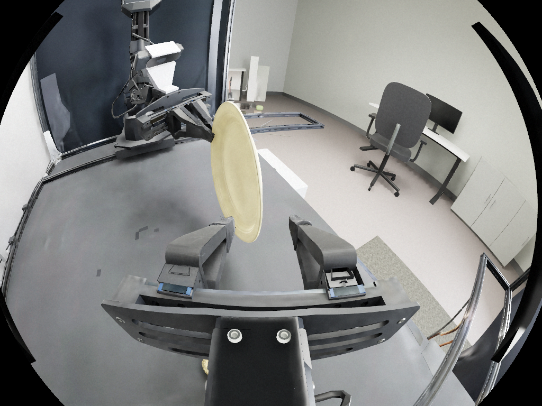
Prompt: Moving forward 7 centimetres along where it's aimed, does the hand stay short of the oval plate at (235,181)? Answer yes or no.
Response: Yes.

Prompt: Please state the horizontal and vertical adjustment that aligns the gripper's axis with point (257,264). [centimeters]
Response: Approximately 1.1 centimetres left and 14.0 centimetres down.

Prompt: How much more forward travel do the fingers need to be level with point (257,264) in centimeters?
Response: Point (257,264) is 7.9 centimetres ahead.

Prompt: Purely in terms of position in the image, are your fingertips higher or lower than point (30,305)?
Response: The fingertips are higher in the image.

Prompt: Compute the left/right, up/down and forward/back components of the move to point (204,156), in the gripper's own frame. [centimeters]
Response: Go 16.9 centimetres left, 5.2 centimetres down and 39.2 centimetres forward.

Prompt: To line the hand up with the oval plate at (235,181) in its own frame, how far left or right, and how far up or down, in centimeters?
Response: Go 3.7 centimetres left and 1.2 centimetres down.

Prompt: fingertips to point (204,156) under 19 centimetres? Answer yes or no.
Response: No.

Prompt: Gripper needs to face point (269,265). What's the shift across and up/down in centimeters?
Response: You'd go 0.8 centimetres right and 14.3 centimetres down.

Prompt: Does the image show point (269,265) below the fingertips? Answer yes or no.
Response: Yes.

